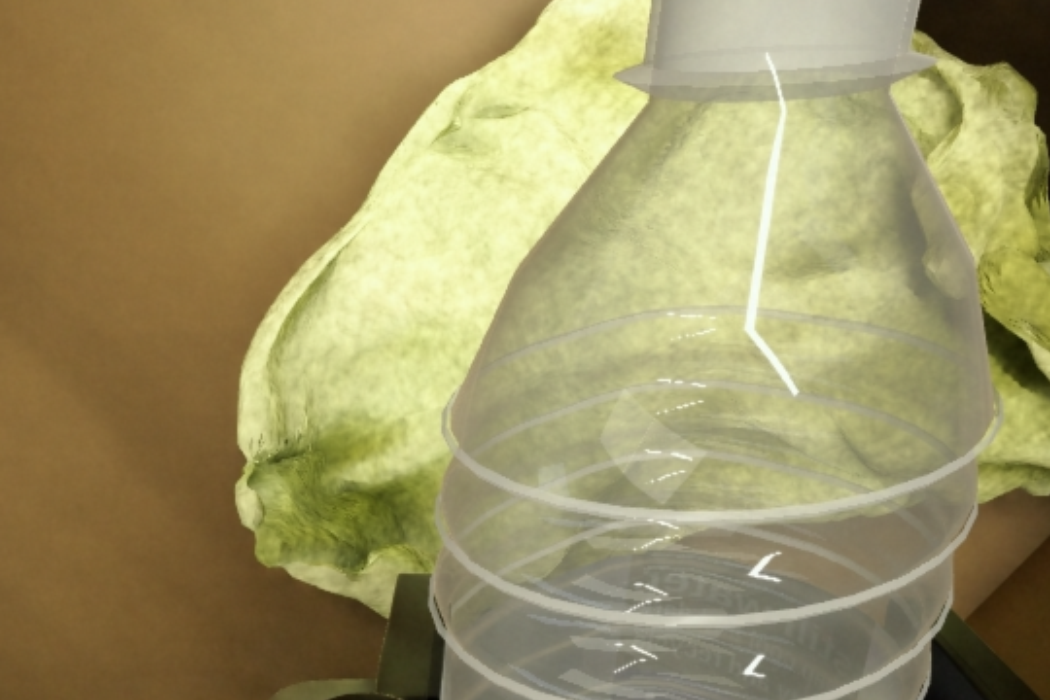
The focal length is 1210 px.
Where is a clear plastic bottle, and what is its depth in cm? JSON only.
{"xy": [804, 430], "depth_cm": 10.7}
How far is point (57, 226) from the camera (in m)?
0.292
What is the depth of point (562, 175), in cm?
24.7
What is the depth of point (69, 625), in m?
0.309
